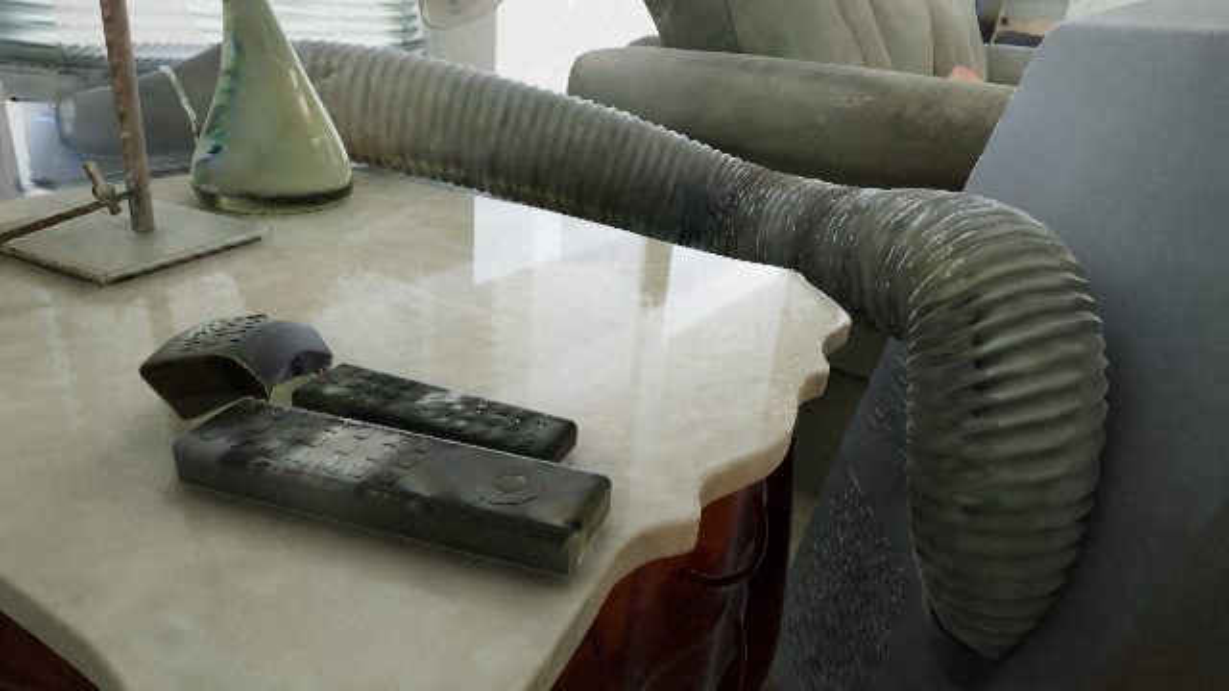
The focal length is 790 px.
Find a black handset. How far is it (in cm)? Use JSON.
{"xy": [289, 350], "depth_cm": 38.4}
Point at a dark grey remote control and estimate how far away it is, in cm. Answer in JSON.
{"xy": [337, 475], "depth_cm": 31.5}
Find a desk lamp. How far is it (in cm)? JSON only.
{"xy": [292, 154], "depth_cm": 70.6}
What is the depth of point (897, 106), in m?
1.019
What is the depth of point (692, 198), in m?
0.844
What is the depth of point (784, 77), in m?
1.108
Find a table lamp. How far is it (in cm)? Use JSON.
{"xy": [102, 262], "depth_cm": 54.0}
